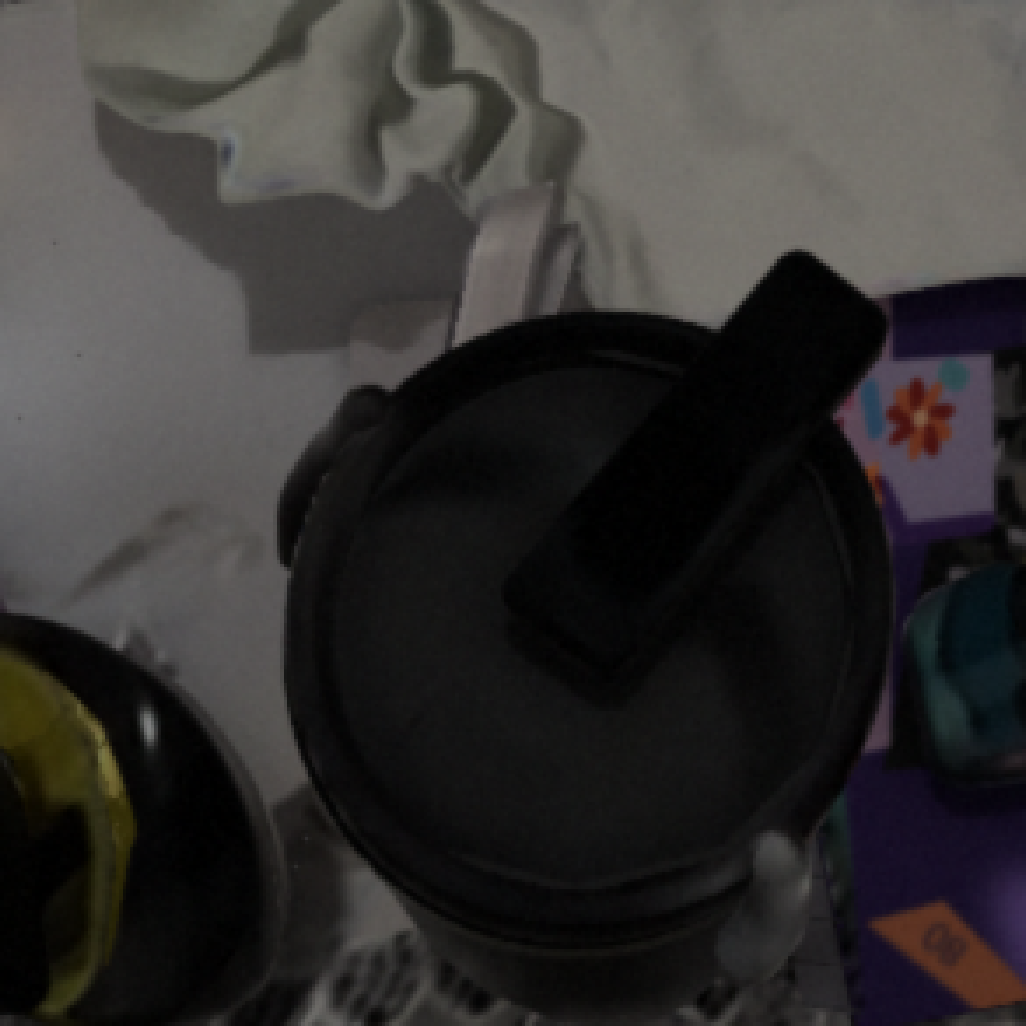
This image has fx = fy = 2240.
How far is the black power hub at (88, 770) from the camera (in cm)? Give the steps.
True span ≈ 10.4 cm
Edge pixels: (25, 613), (192, 1025)
Apparent span = √((192 − 25)² + (1025 − 613)²) = 445 px
Distance from the camera = focal length × true span ÷ apparent span = 2240 × 10.4 ÷ 445 = 52.4 cm
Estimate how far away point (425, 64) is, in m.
0.59
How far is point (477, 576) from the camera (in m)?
0.34
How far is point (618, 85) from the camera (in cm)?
61.0
